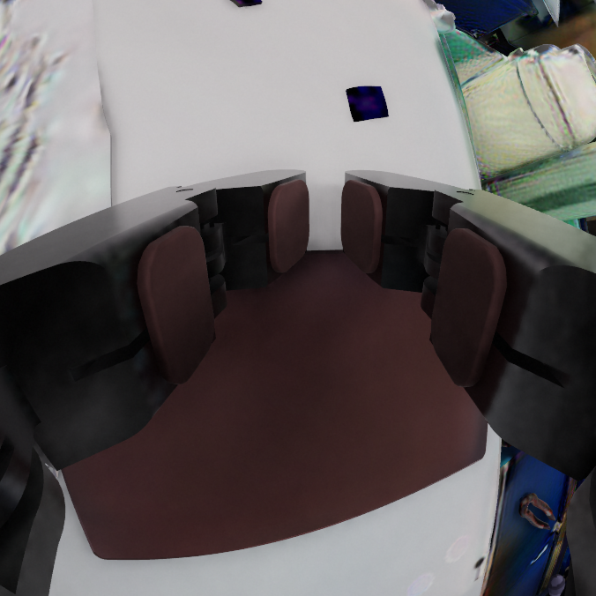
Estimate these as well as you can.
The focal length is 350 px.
Operator: How far is it from the spot at (411, 517) over to the small dark scrap near (372, 104)?
Robot: 251 millimetres
Operator: Estimate depth: the small dark scrap near (372, 104).
Robot: 172 millimetres
Operator: In this picture, how far from the camera is the spot at (132, 541)?
Robot: 122 millimetres
Operator: Tell me which of the spot at (554, 69) and the spot at (448, 253) sits nearer to the lens.
Robot: The spot at (448, 253)
Operator: Pick the farther one: the spot at (474, 177) or the spot at (300, 431).
Robot: The spot at (474, 177)
